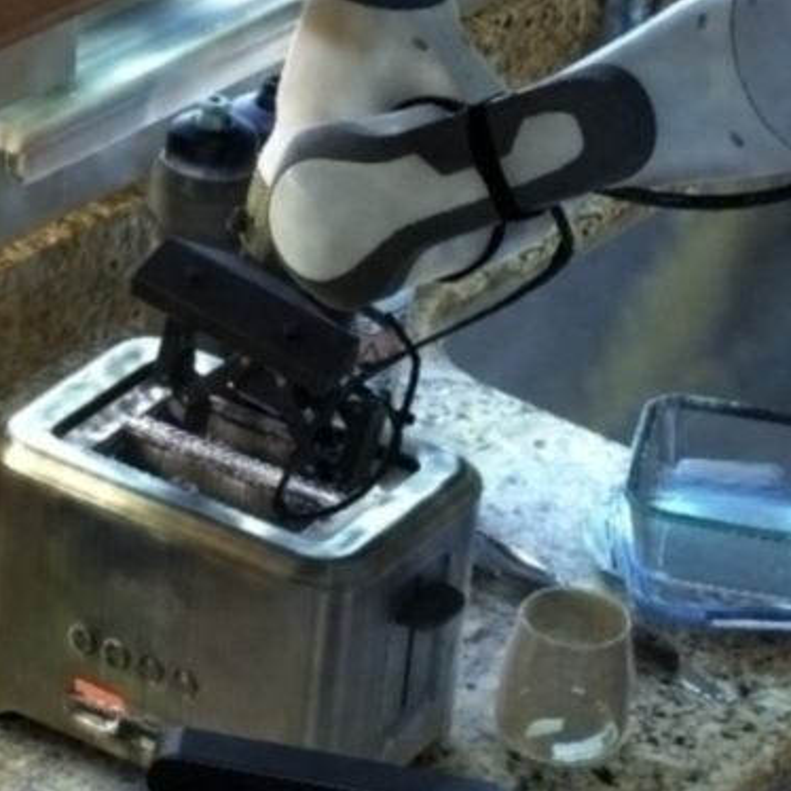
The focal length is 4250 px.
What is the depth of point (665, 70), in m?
2.129
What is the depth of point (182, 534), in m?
2.406
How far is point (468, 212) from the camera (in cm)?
219.0
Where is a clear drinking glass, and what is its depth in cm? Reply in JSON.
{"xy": [548, 711], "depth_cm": 254.6}
